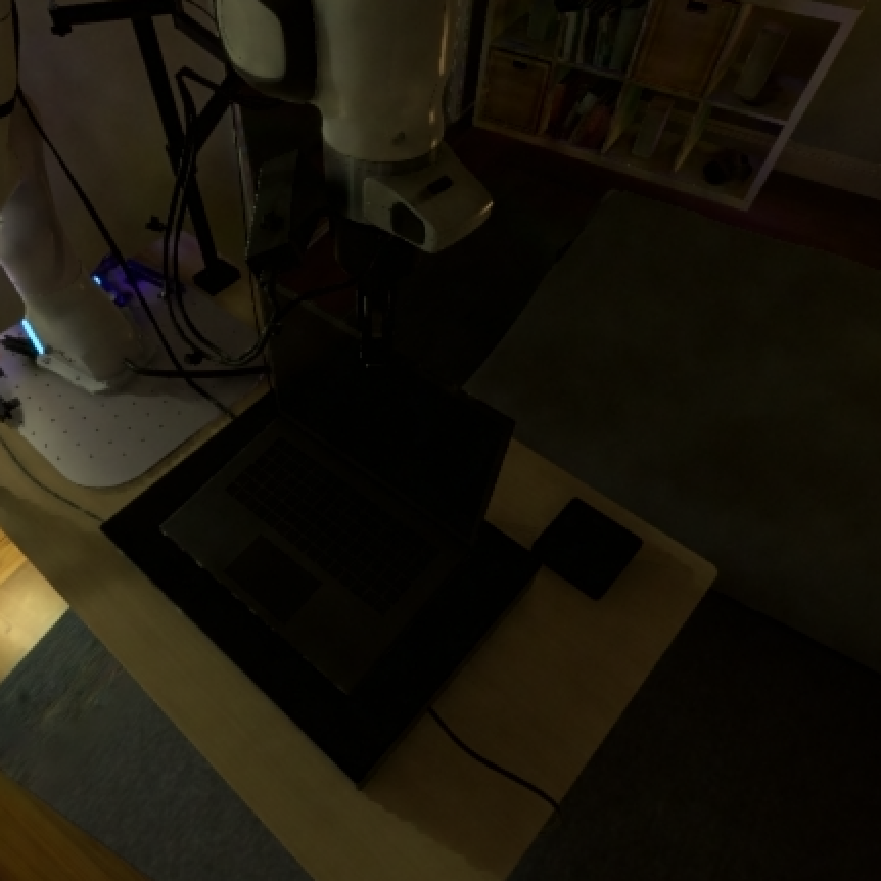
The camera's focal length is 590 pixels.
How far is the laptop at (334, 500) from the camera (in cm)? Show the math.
Physical span ≈ 33.9 cm
Opposite edges: (243, 447), (455, 572)
Apparent span = sqrt((455 - 243)^2 + (572 - 447)^2) = 246 px
Depth = focal length * physical span / apparent span = 590 * 33.9 / 246 = 81.3 cm
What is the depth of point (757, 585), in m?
1.469
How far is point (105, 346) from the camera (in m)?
1.004
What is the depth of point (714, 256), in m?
1.817
